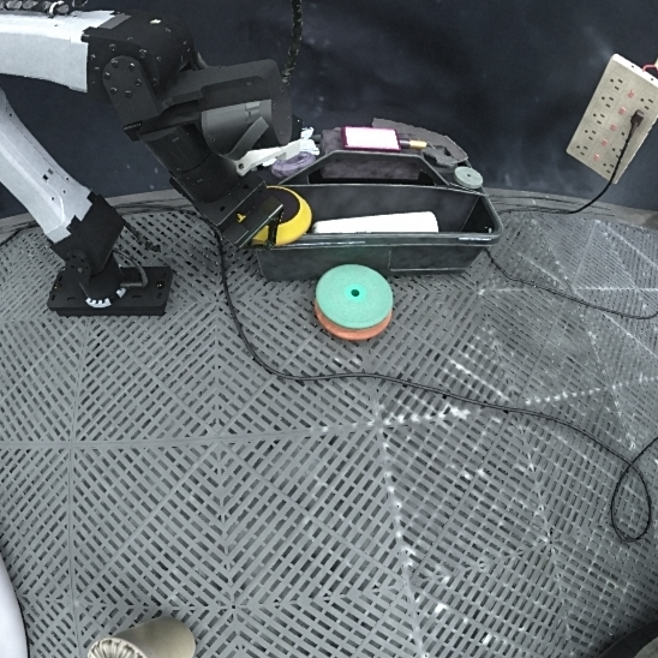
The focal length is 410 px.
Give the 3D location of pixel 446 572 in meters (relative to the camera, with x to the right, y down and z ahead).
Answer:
(0.132, 0.283, 0.401)

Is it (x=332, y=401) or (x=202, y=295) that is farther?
(x=202, y=295)

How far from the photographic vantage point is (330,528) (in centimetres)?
42.3

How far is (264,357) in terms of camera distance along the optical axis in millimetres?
537

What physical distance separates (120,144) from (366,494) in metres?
0.668

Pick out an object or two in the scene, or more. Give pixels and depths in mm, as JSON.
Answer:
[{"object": "dark sponge", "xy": [404, 168], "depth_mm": 550}, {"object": "white magenta rectangular block", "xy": [363, 139], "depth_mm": 512}, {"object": "off-white power strip", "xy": [618, 89], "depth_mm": 443}]

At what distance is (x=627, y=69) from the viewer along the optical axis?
408 millimetres

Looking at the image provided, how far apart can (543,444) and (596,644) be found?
306 mm

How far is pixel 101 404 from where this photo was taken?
0.474 m

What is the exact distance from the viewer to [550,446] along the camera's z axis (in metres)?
0.490

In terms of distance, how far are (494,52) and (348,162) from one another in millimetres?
281

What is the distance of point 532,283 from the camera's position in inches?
24.89

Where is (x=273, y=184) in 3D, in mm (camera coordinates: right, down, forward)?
(-79, -200, 538)

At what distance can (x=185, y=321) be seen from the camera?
0.548 meters

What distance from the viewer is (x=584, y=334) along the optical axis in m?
0.596

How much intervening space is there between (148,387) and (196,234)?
0.267m

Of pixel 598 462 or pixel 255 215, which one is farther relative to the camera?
pixel 598 462

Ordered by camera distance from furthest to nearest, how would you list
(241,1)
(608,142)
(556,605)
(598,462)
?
(608,142) > (598,462) > (241,1) > (556,605)
